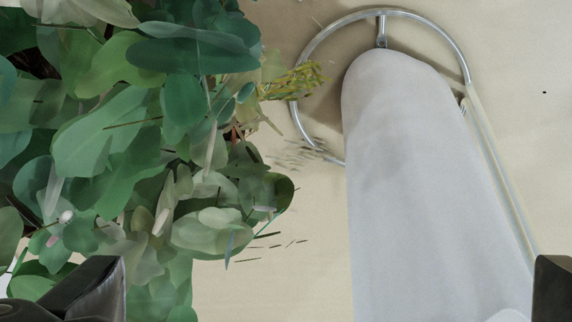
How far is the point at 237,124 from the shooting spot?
0.40m

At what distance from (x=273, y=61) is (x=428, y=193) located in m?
0.10

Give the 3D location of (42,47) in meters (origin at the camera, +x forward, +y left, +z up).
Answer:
(0.307, 0.109, 0.051)

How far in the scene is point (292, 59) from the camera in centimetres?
48.6

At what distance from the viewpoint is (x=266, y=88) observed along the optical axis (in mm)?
407

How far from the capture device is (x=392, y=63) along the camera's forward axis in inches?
17.60

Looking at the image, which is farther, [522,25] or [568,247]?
[568,247]

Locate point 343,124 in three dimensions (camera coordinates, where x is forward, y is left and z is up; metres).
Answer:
(0.451, -0.038, 0.024)

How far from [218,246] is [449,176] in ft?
0.44

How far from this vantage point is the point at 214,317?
0.61 m

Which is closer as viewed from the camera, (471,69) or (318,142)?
(471,69)

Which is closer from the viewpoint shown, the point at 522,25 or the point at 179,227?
the point at 179,227

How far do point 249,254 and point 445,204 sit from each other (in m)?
0.29

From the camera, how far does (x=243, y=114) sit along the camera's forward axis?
0.38m

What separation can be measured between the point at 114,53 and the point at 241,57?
0.05 m

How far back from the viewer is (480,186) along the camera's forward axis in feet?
1.07

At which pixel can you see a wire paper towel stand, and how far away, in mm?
(382, 22), 463 mm

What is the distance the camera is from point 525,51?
0.47 m
